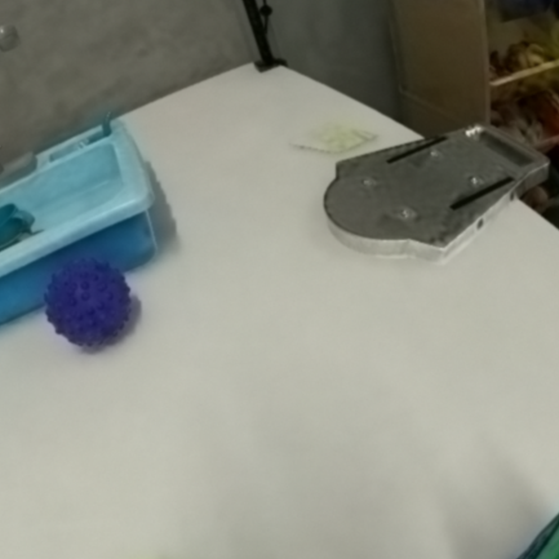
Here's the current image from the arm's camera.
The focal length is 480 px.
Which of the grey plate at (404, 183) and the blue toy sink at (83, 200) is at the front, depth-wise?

the grey plate

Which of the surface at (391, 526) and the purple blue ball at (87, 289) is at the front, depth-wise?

the surface at (391, 526)

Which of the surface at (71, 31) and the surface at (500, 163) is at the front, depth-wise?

the surface at (500, 163)

